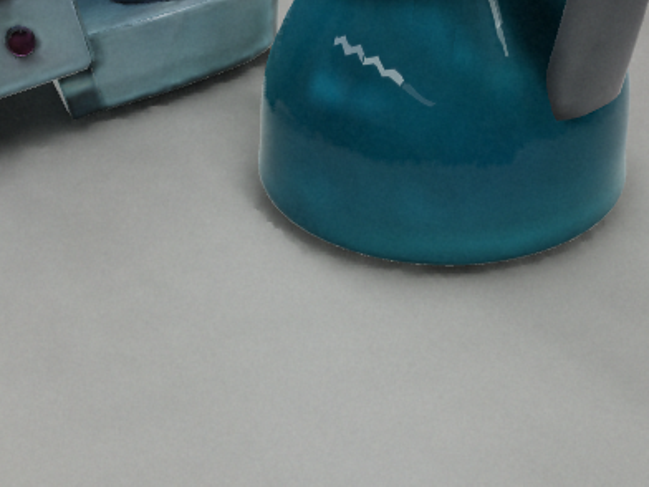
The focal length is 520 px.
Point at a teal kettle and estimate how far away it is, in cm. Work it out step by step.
Pixel: (480, 106)
Edge pixels: (263, 77), (628, 77)
Apparent size = 628 - 263 = 365 px
Physical size: about 9.9 cm
Distance = focal length * physical size / apparent size = 520 * 9.9 / 365 = 14.1 cm
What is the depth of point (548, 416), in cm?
11.1
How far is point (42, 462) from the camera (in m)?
0.119
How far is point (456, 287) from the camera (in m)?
0.144
